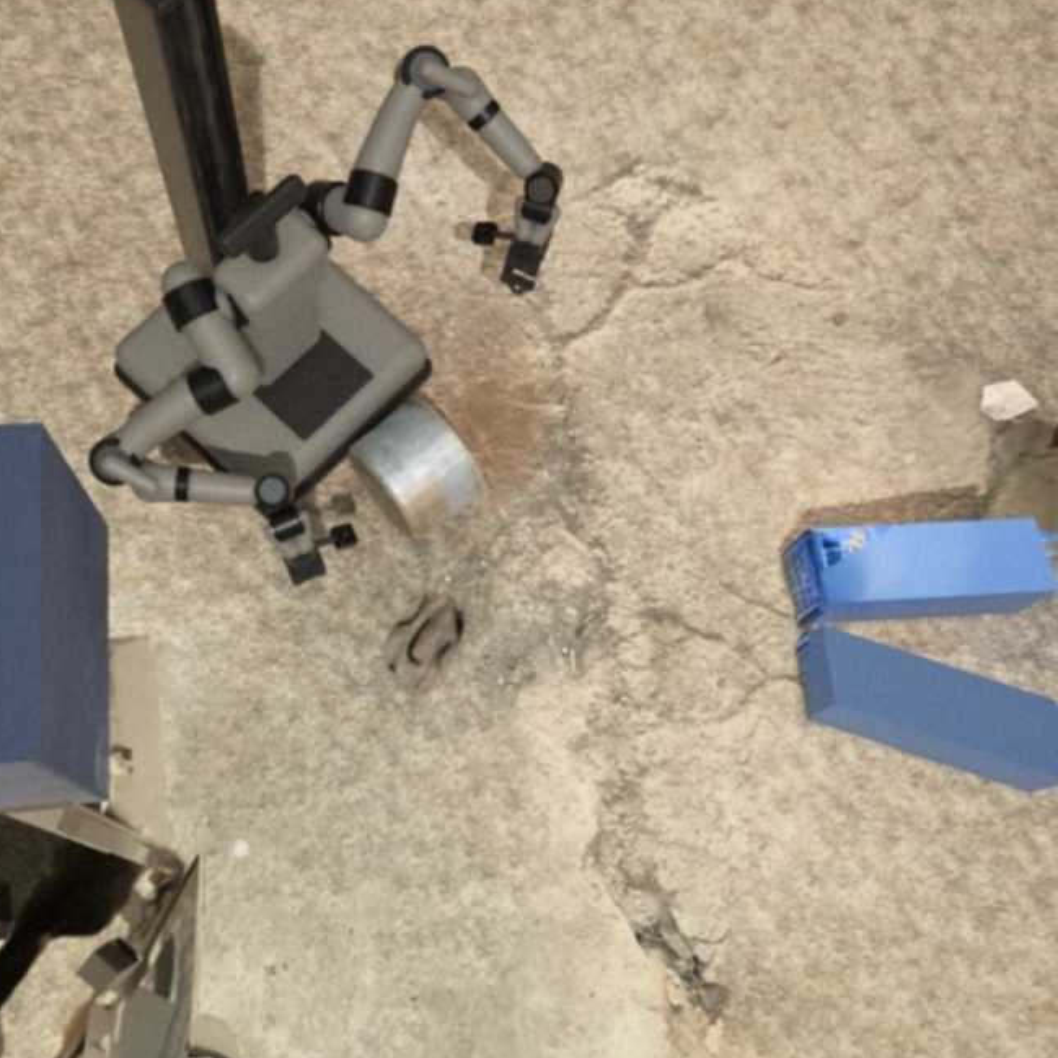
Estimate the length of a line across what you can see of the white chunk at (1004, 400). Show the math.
Actual span: about 11.1 cm
Endpoints: (981, 406), (1030, 394)
Apparent span = sqrt((1030 - 981)^2 + (406 - 394)^2) = 50 px
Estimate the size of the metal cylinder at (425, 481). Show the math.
Actual span: about 23.6 cm
Endpoints: (381, 422), (451, 516)
Apparent span = sqrt((451 - 381)^2 + (516 - 422)^2) = 117 px
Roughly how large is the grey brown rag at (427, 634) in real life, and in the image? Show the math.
Actual span: about 20.2 cm
Endpoints: (398, 677), (453, 598)
Apparent span = sqrt((453 - 398)^2 + (677 - 598)^2) = 96 px
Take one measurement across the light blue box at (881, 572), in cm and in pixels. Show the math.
Actual span: about 50.9 cm
Endpoints: (785, 578), (1049, 563)
Apparent span = sqrt((1049 - 785)^2 + (578 - 563)^2) = 264 px
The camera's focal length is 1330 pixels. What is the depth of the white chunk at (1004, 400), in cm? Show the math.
Distance = focal length * actual span / apparent span = 1330 * 11.1 / 50 = 295.3 cm
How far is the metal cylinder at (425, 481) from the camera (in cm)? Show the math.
Distance = focal length * actual span / apparent span = 1330 * 23.6 / 117 = 268.3 cm
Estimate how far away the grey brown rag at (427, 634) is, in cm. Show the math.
Distance = focal length * actual span / apparent span = 1330 * 20.2 / 96 = 279.9 cm
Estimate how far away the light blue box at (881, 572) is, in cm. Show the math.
Distance = focal length * actual span / apparent span = 1330 * 50.9 / 264 = 256.4 cm
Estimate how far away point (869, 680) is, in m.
2.56
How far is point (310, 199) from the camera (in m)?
2.33
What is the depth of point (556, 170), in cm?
235.7
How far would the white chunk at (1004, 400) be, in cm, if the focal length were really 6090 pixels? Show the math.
Distance = focal length * actual span / apparent span = 6090 * 11.1 / 50 = 1352.0 cm
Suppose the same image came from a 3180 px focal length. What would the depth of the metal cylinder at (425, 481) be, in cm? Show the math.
Distance = focal length * actual span / apparent span = 3180 * 23.6 / 117 = 641.4 cm
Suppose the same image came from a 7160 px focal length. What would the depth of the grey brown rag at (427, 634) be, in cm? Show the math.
Distance = focal length * actual span / apparent span = 7160 * 20.2 / 96 = 1506.6 cm
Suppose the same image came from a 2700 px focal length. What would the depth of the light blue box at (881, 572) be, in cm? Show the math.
Distance = focal length * actual span / apparent span = 2700 * 50.9 / 264 = 520.6 cm
